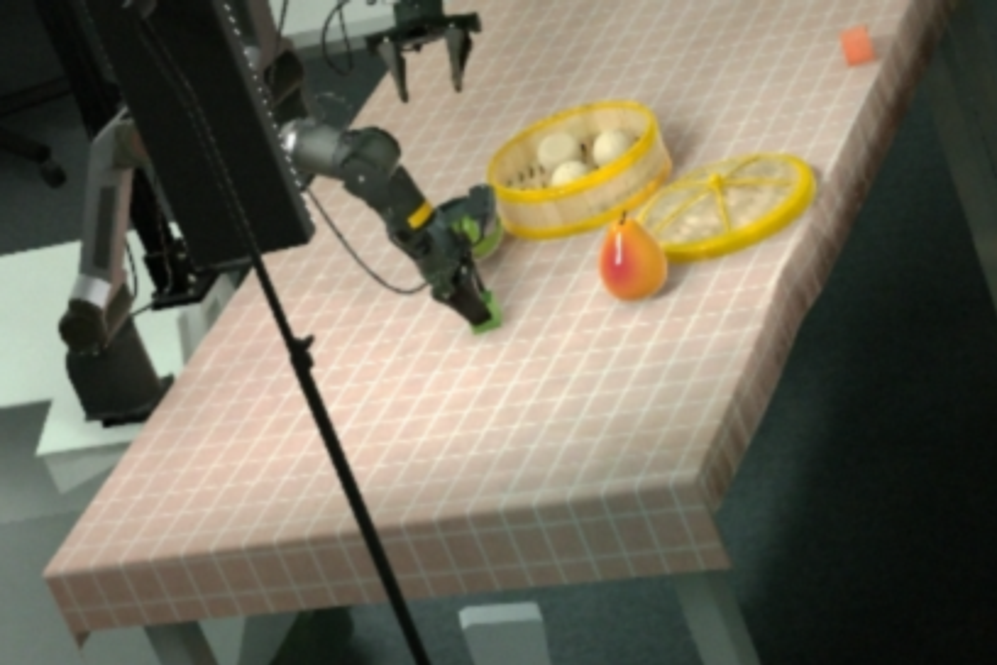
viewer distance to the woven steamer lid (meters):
4.0
